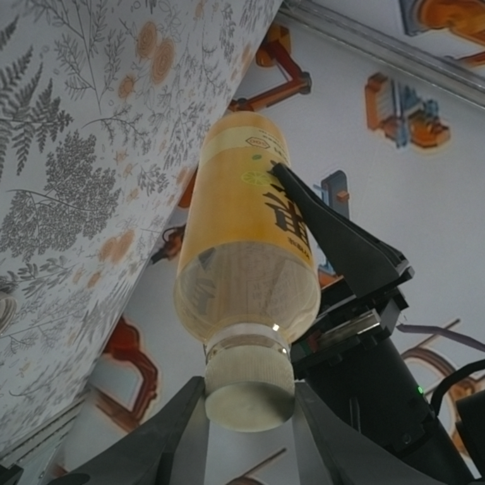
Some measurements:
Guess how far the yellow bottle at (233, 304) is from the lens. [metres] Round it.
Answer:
0.15 m.
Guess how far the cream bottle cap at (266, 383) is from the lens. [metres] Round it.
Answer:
0.12 m.
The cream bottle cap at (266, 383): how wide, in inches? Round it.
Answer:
1 in.
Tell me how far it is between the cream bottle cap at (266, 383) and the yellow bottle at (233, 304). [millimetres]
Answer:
35 mm.
